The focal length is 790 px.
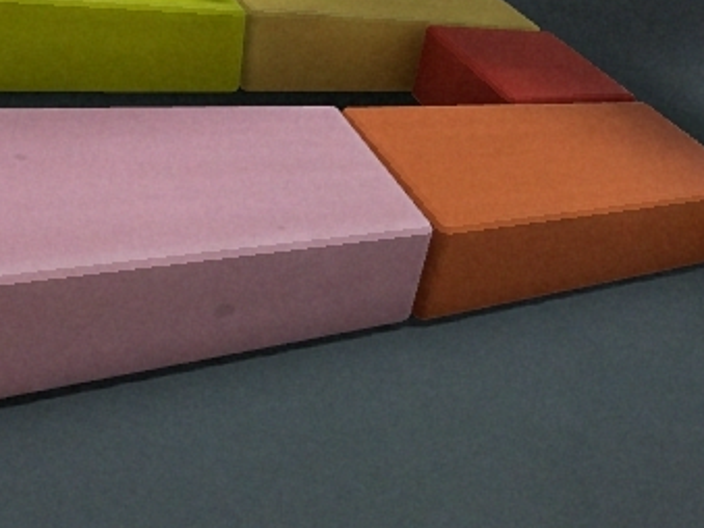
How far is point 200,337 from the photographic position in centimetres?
8.7

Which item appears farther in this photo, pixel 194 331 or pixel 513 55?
pixel 513 55

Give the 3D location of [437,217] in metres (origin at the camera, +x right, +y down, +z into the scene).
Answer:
(0.010, -0.006, 0.093)

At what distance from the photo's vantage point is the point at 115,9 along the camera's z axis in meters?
0.126

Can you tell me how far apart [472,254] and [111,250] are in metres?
0.040

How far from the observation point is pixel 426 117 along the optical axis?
0.114 m

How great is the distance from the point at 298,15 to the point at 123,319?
7.4cm

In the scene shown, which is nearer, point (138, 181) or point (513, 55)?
point (138, 181)

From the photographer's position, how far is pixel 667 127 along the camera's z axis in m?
0.128

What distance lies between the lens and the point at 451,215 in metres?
0.094

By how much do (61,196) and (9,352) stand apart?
0.016 metres

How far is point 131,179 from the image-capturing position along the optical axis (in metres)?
0.089

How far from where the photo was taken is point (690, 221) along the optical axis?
0.370 feet

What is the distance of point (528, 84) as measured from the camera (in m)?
0.132

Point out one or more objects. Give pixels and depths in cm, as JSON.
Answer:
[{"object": "orange block", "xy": [524, 233], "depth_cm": 9.8}, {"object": "pale yellow block", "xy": [374, 30], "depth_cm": 14.4}, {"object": "pink block", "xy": [196, 206], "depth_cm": 8.7}]

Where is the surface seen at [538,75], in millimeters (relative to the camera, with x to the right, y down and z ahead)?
(33, -34, 136)
